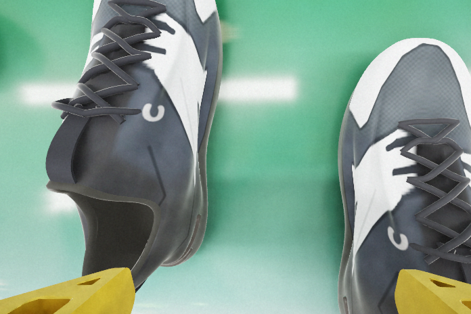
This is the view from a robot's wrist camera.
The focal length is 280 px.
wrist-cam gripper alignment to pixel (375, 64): right: 6.5cm, then up: 6.1cm
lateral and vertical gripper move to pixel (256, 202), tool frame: left: 0.5cm, then down: 4.6cm
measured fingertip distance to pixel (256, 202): 13.3cm
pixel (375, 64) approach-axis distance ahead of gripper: 10.3cm
